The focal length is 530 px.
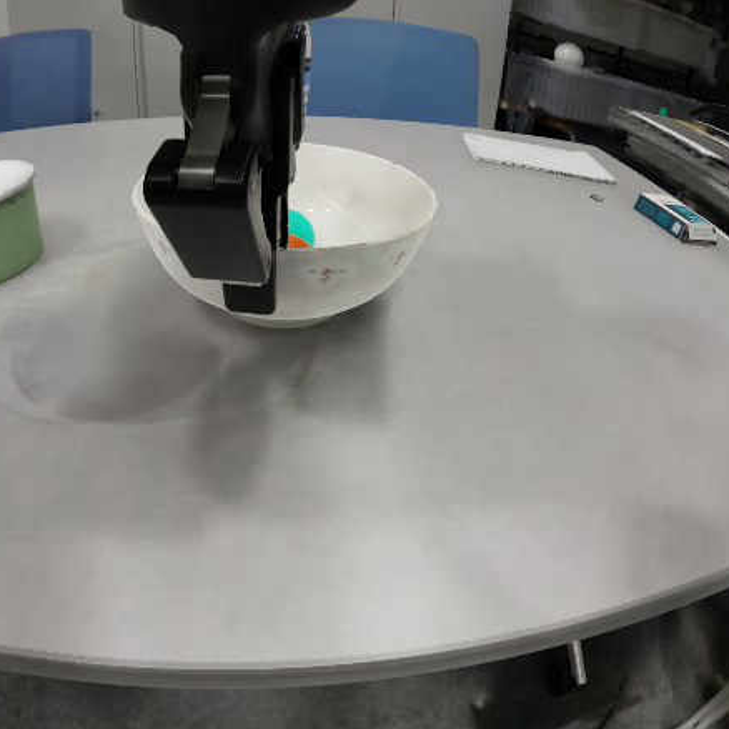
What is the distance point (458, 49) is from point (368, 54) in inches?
7.27

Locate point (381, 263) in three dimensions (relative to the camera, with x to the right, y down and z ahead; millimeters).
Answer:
(9, -49, 255)

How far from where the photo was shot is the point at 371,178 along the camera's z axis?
0.353 m

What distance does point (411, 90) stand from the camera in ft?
3.188

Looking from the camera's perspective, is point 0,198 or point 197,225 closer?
point 197,225

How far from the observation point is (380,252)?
0.246m

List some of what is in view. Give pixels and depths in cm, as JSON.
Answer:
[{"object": "small blue box", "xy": [676, 215], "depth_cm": 53.5}, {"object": "white rectangular slab", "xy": [566, 160], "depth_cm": 70.8}]

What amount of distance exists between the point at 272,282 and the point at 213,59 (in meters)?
0.100

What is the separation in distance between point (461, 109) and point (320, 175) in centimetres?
73.6

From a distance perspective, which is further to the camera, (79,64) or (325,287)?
(79,64)

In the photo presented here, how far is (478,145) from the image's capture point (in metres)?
0.690

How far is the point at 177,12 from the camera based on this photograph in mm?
107

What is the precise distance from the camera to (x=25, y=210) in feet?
1.020

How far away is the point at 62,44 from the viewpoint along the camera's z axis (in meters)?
0.917

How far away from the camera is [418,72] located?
957mm

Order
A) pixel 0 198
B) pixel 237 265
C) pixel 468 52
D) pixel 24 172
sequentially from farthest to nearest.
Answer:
1. pixel 468 52
2. pixel 24 172
3. pixel 0 198
4. pixel 237 265

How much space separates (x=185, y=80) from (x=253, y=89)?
19mm

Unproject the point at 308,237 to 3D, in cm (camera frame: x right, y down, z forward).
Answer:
(-3.5, -8.0, 32.6)
